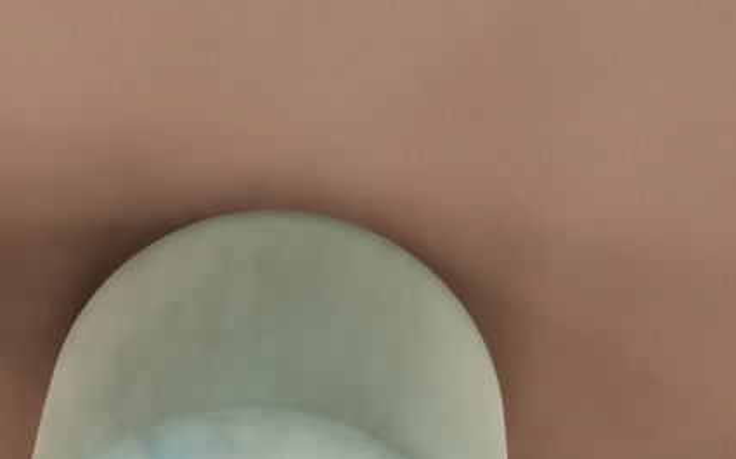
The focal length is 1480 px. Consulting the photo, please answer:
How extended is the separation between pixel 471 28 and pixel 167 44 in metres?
0.05

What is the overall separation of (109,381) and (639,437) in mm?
102

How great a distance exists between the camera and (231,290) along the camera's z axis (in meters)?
0.20

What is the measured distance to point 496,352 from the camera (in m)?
0.25

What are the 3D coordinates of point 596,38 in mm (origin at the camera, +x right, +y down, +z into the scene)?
(36, -30, 239)

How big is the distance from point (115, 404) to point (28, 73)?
0.08 meters

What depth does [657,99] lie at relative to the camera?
0.790ft

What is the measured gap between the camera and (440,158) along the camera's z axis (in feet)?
0.79

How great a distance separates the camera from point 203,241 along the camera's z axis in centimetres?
22.8

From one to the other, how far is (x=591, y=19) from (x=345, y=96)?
4.1 centimetres

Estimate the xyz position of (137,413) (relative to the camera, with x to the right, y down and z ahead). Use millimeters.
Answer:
(-27, 21, 170)

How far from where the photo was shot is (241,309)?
194mm

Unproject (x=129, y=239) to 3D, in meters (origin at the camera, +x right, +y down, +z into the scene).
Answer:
(-0.039, 0.002, 0.242)

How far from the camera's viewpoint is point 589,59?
0.786 feet

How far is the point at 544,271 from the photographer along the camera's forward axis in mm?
245

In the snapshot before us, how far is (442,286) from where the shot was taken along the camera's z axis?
0.789 ft
